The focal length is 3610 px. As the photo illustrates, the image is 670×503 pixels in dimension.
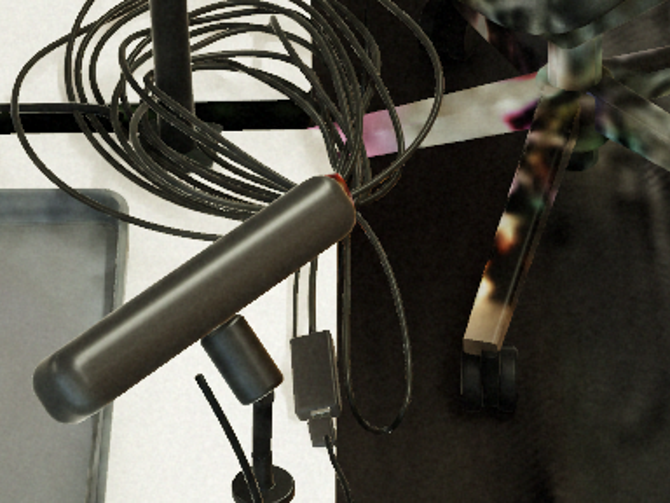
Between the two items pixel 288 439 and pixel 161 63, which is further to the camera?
pixel 161 63

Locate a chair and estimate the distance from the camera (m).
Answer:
(557,142), 3.444 m

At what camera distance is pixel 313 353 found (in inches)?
87.73

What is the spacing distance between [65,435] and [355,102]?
1.140 ft

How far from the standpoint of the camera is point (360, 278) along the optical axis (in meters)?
3.528

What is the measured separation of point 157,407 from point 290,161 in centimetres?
26.7

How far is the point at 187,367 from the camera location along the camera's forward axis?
2254 mm

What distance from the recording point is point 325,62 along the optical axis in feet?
8.153

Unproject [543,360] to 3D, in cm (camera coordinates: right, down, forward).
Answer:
(19.8, 10.3, 342.2)

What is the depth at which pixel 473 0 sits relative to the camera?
3.055 metres

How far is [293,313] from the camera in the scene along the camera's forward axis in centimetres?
227.5

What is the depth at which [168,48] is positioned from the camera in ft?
7.779

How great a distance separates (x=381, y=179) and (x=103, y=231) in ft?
0.605

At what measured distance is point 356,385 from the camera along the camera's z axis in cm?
339.9

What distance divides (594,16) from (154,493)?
3.226 ft

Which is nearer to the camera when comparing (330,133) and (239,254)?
(239,254)

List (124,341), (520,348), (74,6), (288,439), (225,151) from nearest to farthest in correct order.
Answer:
(124,341)
(288,439)
(225,151)
(74,6)
(520,348)

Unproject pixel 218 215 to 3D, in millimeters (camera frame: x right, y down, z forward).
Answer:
(-76, -23, 2358)

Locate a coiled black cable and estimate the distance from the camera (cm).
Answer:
[351,173], 238.4 cm
